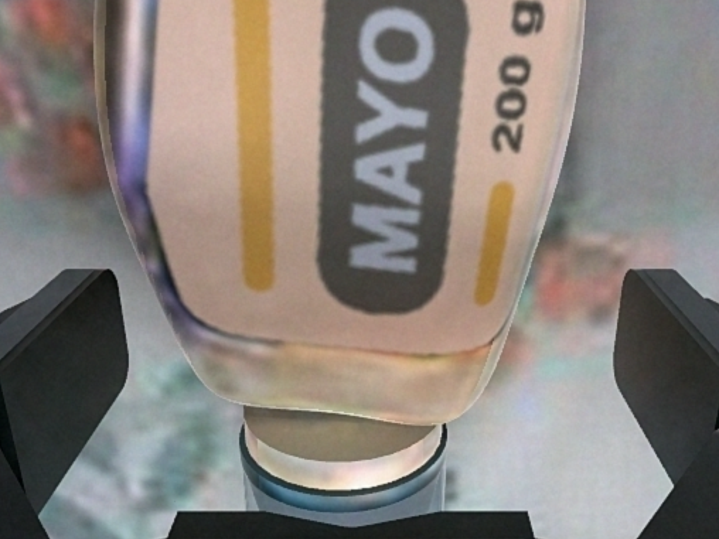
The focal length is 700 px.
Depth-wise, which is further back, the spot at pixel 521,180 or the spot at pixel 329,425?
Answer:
the spot at pixel 329,425
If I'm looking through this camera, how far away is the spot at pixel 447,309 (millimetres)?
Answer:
118 millimetres
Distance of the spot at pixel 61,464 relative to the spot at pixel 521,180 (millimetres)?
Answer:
80 millimetres
